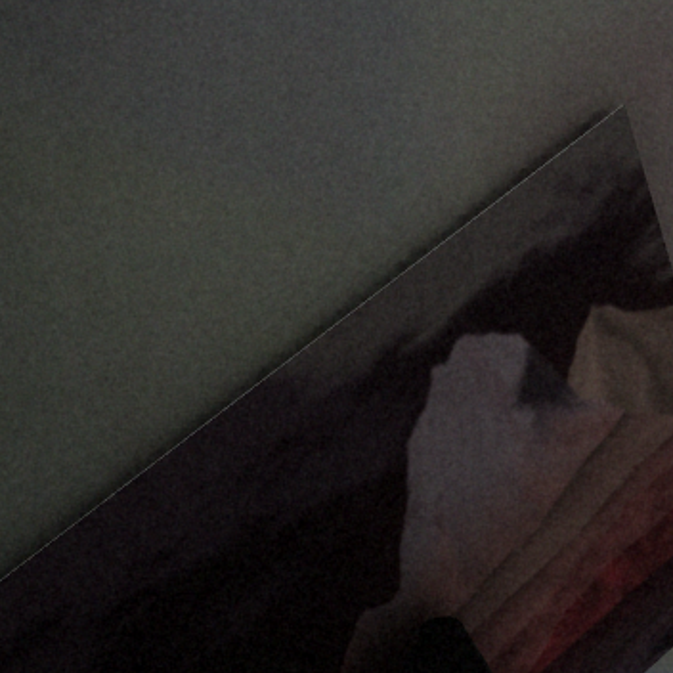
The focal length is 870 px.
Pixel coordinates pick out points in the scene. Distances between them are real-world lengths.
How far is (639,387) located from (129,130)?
0.069 meters

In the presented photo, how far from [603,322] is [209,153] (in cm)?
5.0

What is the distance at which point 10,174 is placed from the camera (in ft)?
0.239

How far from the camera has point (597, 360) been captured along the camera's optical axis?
10.4cm

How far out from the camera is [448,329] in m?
0.092

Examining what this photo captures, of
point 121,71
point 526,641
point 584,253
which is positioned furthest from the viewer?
point 526,641

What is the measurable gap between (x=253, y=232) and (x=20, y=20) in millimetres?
24

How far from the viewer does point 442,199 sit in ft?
0.294

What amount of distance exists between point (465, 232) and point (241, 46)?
0.028 metres

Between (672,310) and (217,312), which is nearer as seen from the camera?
(217,312)

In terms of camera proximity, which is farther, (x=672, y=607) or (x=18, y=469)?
(x=672, y=607)

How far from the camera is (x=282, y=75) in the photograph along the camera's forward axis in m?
0.079

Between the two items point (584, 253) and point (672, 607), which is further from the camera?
point (672, 607)

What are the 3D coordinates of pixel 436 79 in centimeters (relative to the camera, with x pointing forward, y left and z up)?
(8.5, -1.0, 2.4)

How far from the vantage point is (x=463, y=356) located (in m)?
0.095

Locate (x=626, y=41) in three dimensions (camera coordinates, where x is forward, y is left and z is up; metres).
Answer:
(0.092, -0.030, 0.031)

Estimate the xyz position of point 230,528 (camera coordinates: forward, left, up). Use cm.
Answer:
(9.0, 1.1, -2.0)

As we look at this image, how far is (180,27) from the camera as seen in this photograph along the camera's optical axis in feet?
0.243

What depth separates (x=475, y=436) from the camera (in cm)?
10.0

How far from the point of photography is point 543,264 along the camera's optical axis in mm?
95

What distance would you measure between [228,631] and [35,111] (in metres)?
0.056

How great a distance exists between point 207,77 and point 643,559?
0.091 m

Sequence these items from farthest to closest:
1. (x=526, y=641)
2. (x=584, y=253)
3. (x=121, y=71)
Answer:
(x=526, y=641), (x=584, y=253), (x=121, y=71)
